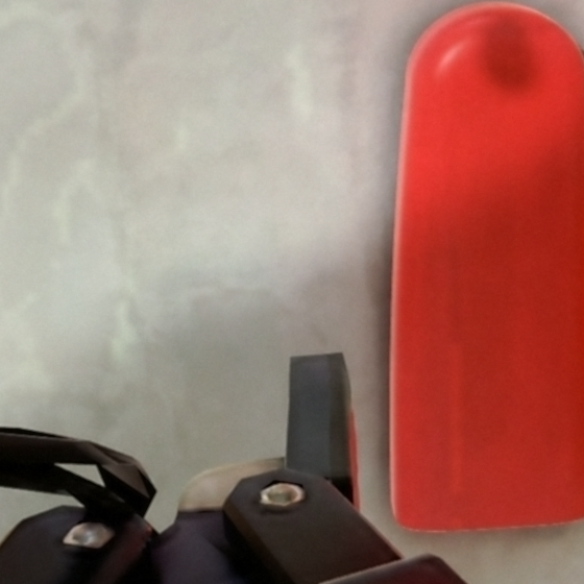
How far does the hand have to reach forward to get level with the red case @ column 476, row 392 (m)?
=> 0.061
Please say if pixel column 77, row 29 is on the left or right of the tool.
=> left
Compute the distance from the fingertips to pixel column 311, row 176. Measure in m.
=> 0.088
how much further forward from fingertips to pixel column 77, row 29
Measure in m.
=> 0.076
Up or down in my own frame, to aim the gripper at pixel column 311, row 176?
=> up
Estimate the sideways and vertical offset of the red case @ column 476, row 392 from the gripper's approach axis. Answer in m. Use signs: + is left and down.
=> 0.002, 0.027
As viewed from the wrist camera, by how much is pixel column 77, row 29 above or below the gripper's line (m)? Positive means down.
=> -0.043
